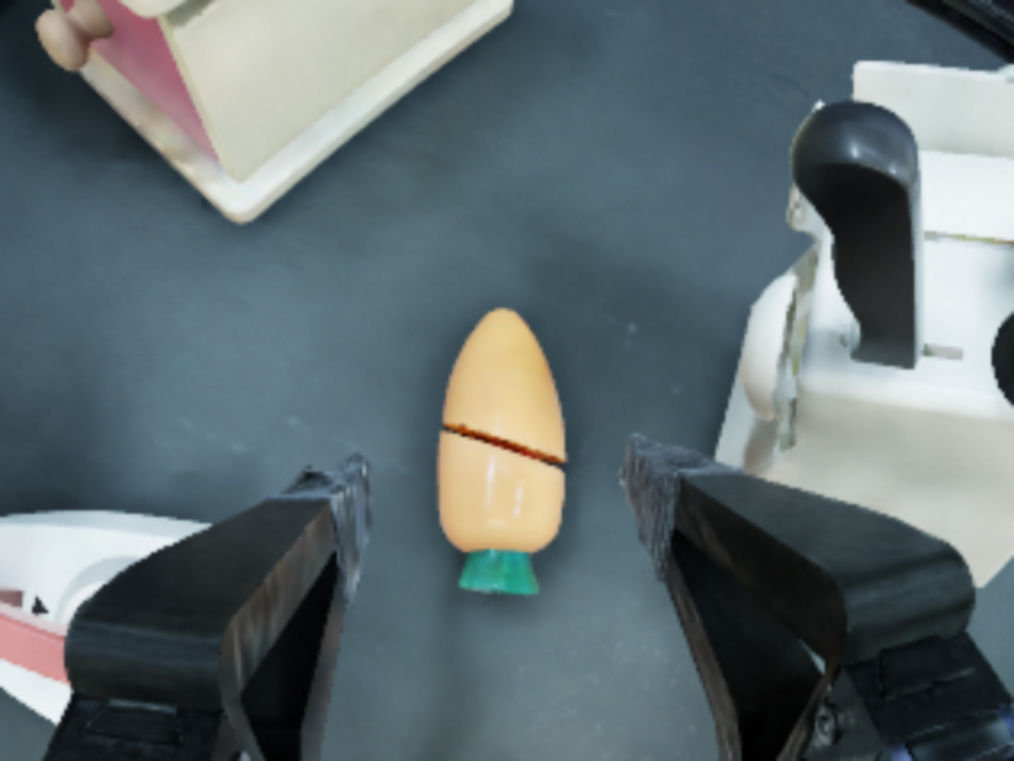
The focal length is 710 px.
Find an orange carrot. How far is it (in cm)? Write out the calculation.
Location: (502, 480)
Edges: (502, 443), (502, 590)
Size in the image = 590 − 443 = 147 px
Physical size ≈ 3.8 cm
Depth = focal length × physical size / size in the image = 710 × 3.8 / 147 = 18.4 cm
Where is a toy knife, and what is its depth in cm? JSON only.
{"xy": [855, 178], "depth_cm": 7.7}
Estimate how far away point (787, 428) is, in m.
0.162
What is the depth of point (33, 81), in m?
0.263
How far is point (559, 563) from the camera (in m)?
0.204
